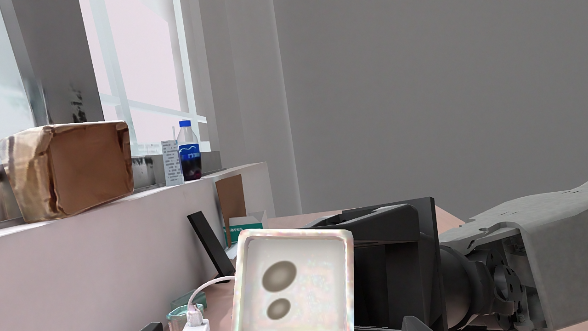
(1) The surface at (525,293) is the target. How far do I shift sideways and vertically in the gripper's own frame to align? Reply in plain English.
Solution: Go 21.5 centimeters to the right and 15.1 centimeters down.
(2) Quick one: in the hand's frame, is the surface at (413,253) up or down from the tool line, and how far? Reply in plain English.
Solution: Move the gripper 3.5 centimeters down.
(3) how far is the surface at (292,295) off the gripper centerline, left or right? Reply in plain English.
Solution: About 0.3 centimeters to the right.
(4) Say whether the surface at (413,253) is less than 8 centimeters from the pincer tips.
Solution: no
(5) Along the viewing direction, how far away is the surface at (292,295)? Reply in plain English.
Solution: Roughly 13.7 centimeters.
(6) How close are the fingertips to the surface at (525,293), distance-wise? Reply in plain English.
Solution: Roughly 33.1 centimeters.
